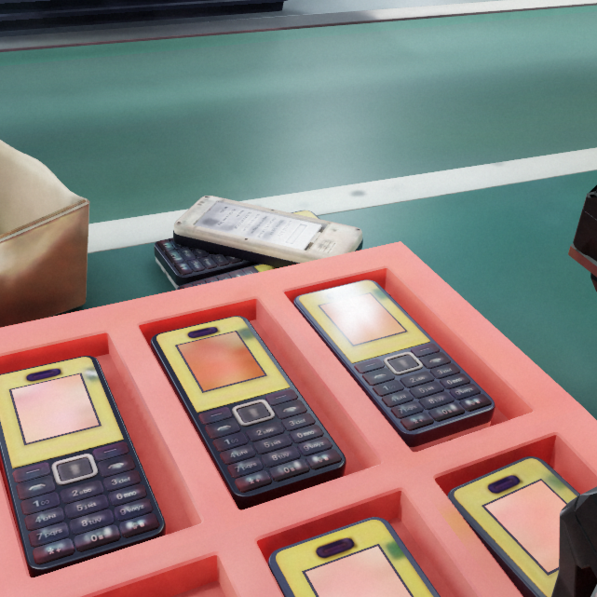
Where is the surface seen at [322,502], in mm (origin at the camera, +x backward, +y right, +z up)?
(-348, 9, -76)

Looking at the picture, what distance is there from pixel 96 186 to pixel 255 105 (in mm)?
205

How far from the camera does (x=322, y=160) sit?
742 millimetres

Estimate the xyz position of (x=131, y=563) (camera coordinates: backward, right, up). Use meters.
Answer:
(-0.324, -0.057, -0.091)

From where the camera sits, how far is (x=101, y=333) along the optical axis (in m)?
0.437

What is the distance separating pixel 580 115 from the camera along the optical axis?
84.6 cm

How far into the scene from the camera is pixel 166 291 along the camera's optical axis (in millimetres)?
569

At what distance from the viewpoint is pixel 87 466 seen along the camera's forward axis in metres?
0.362

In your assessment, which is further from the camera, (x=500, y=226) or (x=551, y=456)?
(x=500, y=226)

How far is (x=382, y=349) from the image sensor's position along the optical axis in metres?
0.430

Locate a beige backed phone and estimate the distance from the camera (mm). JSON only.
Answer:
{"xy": [347, 238], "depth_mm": 571}

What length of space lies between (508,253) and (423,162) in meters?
0.155

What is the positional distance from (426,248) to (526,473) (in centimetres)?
27.9

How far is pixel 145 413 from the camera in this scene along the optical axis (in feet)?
1.297

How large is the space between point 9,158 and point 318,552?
0.338 meters

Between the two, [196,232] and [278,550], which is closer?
[278,550]

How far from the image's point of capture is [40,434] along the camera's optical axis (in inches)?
14.80

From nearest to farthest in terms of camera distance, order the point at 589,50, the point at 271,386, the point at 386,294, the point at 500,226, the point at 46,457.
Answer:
the point at 46,457
the point at 271,386
the point at 386,294
the point at 500,226
the point at 589,50
